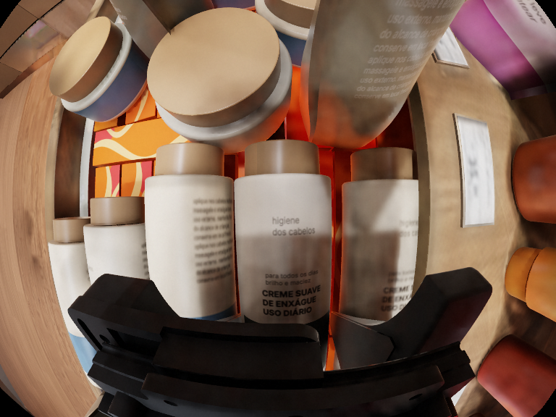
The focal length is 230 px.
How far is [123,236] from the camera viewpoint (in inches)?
4.73

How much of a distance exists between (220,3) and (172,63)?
11.4cm

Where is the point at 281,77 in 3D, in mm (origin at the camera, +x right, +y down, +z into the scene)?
(2, -75, 116)

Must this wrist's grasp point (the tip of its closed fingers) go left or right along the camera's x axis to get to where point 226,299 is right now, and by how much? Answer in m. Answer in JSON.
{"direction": "left", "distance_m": 0.038}

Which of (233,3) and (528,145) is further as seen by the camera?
(233,3)

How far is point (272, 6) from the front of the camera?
10.7 cm

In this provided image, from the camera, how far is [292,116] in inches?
6.46

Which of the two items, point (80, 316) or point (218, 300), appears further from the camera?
point (218, 300)

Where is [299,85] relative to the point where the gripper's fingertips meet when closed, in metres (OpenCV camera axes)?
(0.010, -0.175, 0.016)

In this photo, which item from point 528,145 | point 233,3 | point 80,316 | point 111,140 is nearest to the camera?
point 80,316

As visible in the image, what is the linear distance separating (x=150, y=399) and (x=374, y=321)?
0.097m

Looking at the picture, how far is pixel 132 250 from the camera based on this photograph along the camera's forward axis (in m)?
0.124

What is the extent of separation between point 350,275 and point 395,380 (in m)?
0.107

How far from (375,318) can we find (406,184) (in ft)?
0.251

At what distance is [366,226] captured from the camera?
11.7 centimetres

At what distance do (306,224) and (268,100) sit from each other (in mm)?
71

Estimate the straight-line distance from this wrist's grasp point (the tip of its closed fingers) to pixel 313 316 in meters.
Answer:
0.040

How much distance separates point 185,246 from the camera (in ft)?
0.367

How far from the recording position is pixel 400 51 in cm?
4.7

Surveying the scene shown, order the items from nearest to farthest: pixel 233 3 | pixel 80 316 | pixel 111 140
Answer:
pixel 80 316
pixel 233 3
pixel 111 140

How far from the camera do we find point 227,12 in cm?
9.6

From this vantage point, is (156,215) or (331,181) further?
(331,181)

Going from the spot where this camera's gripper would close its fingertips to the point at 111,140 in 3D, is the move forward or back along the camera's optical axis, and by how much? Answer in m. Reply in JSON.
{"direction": "forward", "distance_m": 0.021}

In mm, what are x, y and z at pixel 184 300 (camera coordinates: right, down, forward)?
(-52, 51, 112)

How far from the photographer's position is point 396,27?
0.120 feet

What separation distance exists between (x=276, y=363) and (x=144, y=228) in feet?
0.450

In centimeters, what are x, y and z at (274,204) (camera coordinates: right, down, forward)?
(-0.2, -0.2, 10.9)
